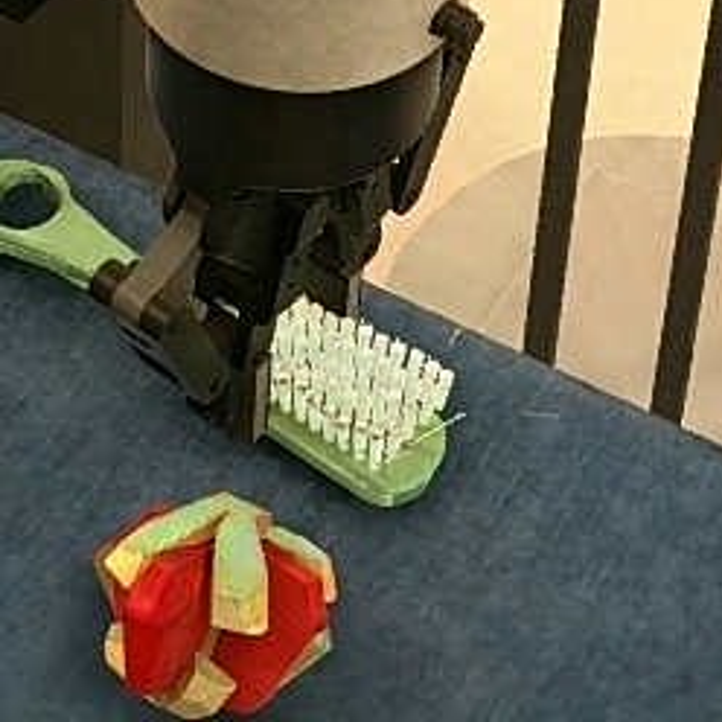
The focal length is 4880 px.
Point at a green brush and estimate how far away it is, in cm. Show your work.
Pixel: (336, 391)
Endpoints: (319, 468), (386, 334)
Apparent size = sqrt((386 - 319)^2 + (468 - 334)^2) = 150 px
Real size ≈ 4.1 cm
Depth = focal length * real size / apparent size = 4880 * 4.1 / 150 = 133.4 cm
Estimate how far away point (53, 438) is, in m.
1.33
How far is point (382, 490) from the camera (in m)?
1.32
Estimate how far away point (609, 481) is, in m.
1.34
